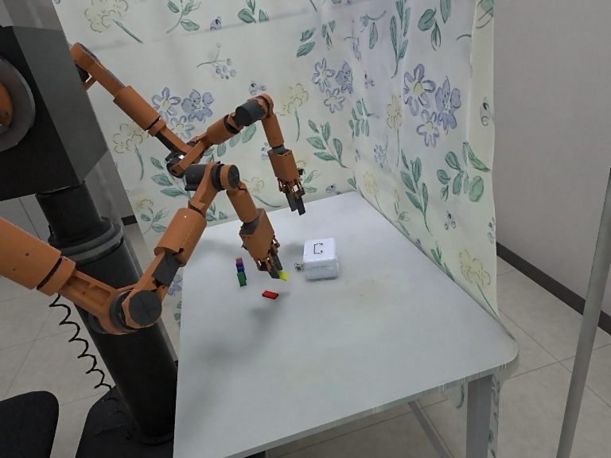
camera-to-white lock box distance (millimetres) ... 1117
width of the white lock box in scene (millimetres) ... 99
